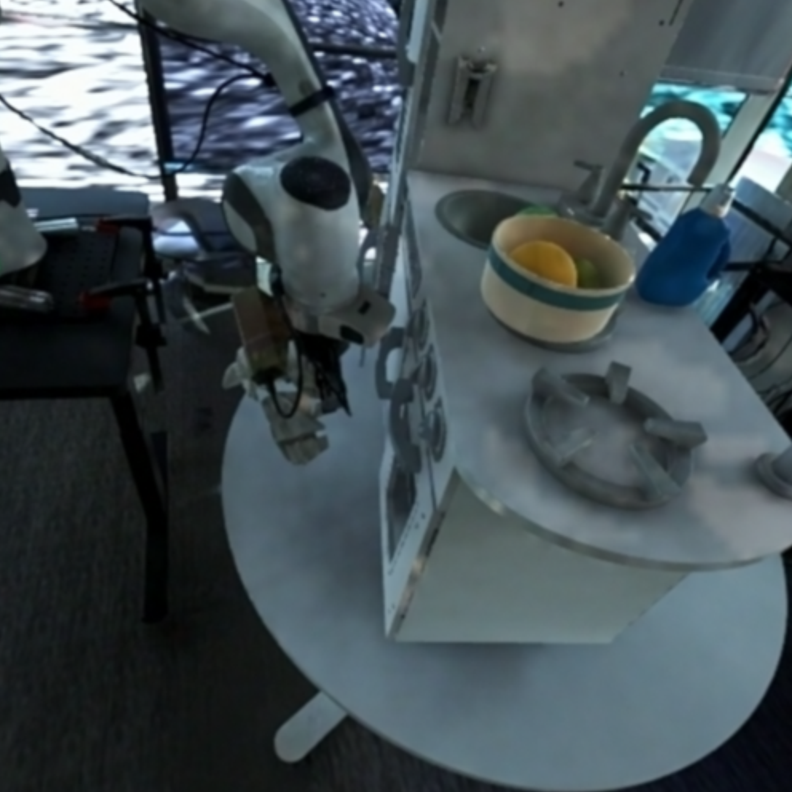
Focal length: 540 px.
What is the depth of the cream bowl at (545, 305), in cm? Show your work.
True size ≈ 11.2 cm
Opposite edges: (488, 257), (619, 301)
Size in pixels = √((619 − 488)² + (301 − 257)²) = 138 px
Distance = focal length × true size ÷ size in pixels = 540 × 11.2 ÷ 138 = 43.8 cm
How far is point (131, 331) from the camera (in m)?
0.867
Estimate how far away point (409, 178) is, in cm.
72.9
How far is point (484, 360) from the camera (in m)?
0.477
